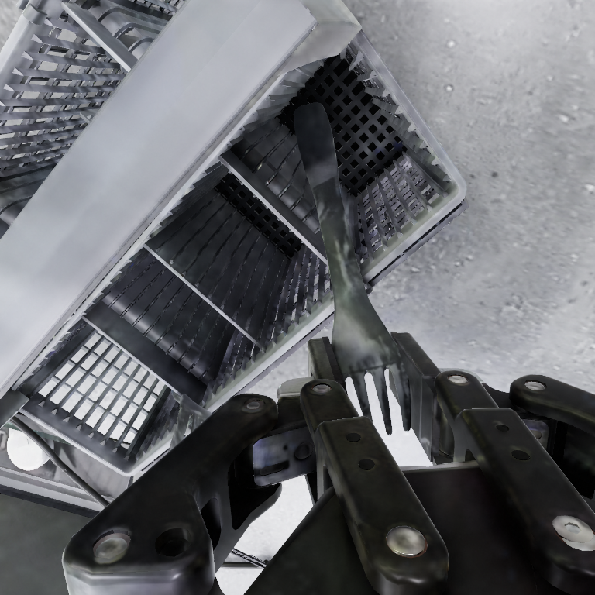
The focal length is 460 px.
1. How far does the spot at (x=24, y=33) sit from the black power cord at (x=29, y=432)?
Approximately 334 mm.
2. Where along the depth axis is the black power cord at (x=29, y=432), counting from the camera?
Approximately 384 mm.
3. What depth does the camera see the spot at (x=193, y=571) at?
The depth is 71 mm.
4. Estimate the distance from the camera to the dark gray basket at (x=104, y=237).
Looks like 77 mm.
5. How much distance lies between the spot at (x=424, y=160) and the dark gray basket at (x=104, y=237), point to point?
roughly 159 mm
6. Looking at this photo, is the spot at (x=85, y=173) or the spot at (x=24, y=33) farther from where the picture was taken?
That would be the spot at (x=24, y=33).
